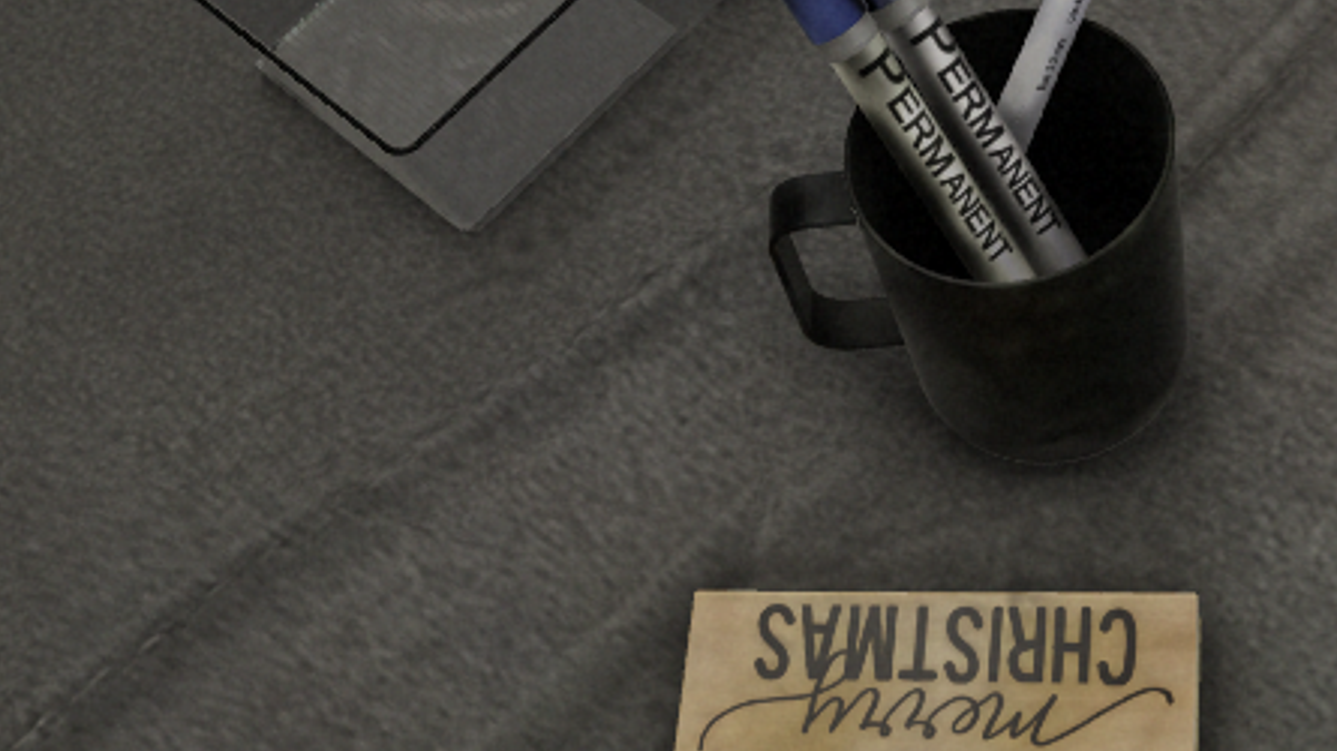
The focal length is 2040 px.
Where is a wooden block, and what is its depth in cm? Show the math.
Pixel: (806, 725)
Opposite edges: (682, 686), (1198, 696)
Span in the image = √((1198 − 682)² + (696 − 686)²) = 516 px
Real span ≈ 13.6 cm
Depth = focal length × real span ÷ span in the image = 2040 × 13.6 ÷ 516 = 53.8 cm
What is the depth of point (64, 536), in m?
0.626
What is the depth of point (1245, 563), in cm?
55.8
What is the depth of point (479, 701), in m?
0.578
